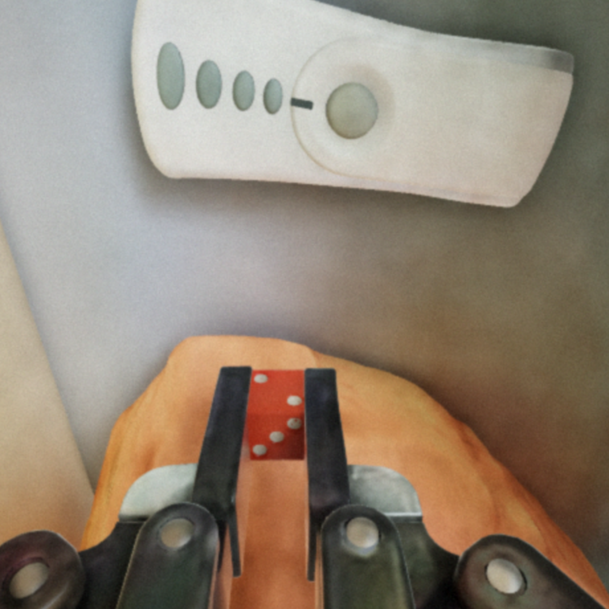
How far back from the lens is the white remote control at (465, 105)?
14.4cm.
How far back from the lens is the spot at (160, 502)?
8.2cm.
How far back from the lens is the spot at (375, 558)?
6.8cm.
